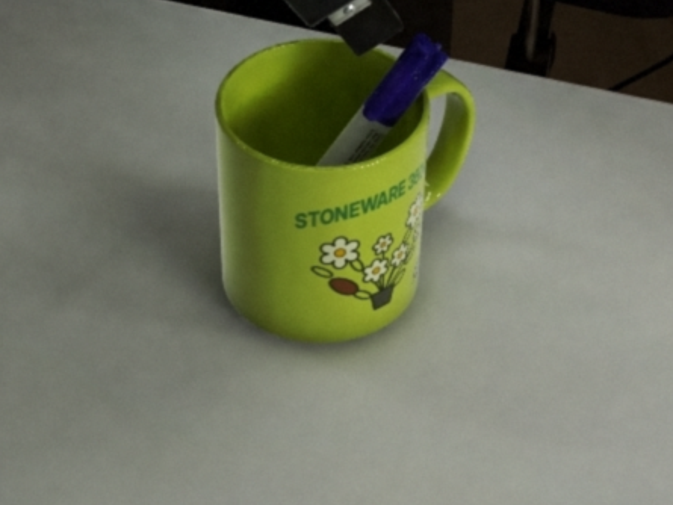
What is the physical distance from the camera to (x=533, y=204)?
1.00m

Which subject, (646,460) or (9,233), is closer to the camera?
(646,460)

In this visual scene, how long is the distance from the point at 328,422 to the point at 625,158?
0.21 meters

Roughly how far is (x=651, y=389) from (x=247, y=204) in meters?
0.18

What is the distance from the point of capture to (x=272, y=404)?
909mm

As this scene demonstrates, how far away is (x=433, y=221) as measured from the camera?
0.99 meters

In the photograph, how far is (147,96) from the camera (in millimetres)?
1056

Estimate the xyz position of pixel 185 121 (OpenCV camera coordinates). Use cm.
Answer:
(-7.0, -6.0, 104.2)

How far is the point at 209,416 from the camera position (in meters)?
0.90

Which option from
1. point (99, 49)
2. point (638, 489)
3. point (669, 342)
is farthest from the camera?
point (99, 49)

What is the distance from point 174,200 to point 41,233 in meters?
0.06

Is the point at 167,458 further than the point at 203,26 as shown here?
No

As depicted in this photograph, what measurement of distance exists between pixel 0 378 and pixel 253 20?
0.26 meters

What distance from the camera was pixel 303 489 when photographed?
34.49 inches

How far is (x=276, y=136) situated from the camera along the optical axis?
95.9cm

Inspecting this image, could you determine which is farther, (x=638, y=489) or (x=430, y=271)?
(x=430, y=271)

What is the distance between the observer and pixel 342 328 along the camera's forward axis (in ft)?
3.05

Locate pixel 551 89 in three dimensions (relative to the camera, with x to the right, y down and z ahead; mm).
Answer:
(102, -77, 1064)

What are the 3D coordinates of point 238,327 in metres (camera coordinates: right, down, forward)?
(-0.041, 0.031, 0.942)

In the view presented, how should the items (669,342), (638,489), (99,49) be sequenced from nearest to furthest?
(638,489), (669,342), (99,49)

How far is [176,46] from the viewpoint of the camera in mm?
1085

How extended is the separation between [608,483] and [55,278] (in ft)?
0.83

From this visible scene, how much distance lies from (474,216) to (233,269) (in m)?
0.12
